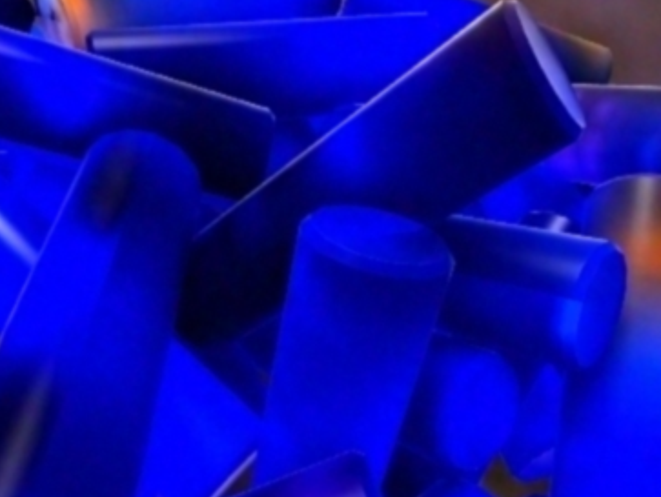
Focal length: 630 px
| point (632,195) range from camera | 3.9 inches. |
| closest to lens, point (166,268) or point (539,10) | Point (166,268). |
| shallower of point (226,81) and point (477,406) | Point (477,406). |
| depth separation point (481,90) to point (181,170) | 1.0 inches. |
